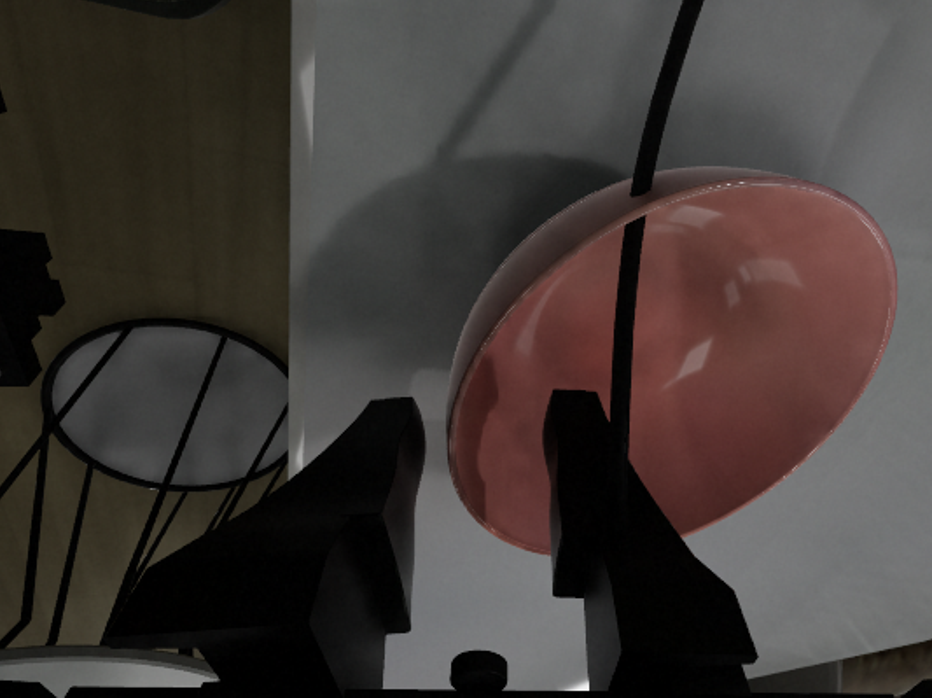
side shift to align with point (656,109) (centimeters; count right as positive) = 3.7
point (684,432) left-right relation to gripper = right
point (728,403) depth (centimeters) = 18.7
end effector lateral offset to point (728,403) (centimeters; positive means right) = 9.1
remaining gripper advance to point (684,432) (centimeters) = 3.3
